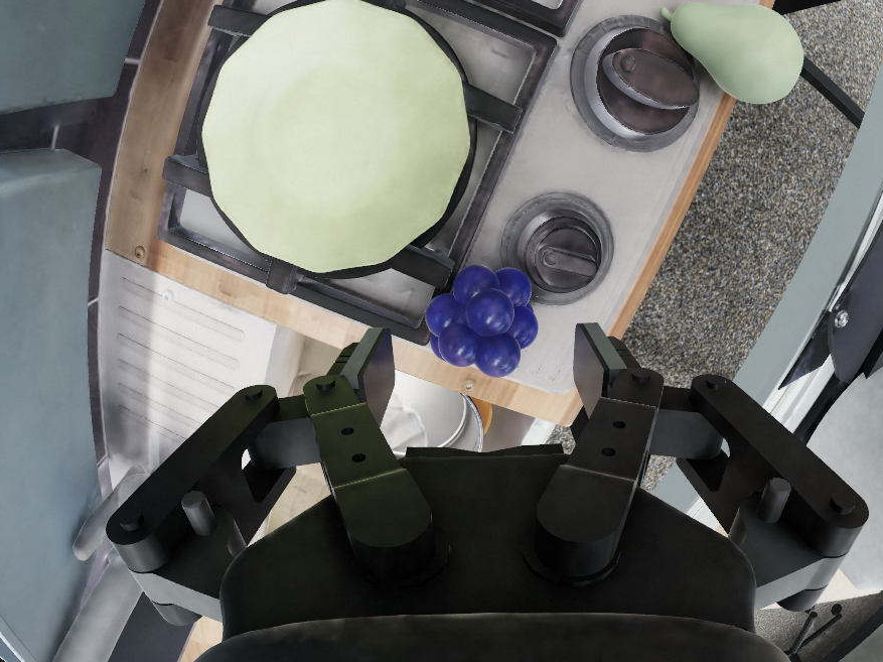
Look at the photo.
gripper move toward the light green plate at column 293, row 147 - left by 2.7 inches, up by 2.8 inches, forward by 0.8 inches
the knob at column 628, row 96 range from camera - 6.3 inches
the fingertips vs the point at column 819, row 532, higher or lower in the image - higher
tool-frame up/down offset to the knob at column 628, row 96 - up by 3.5 inches
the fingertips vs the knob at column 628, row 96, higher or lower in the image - lower
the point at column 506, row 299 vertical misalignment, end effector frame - up by 0.5 inches
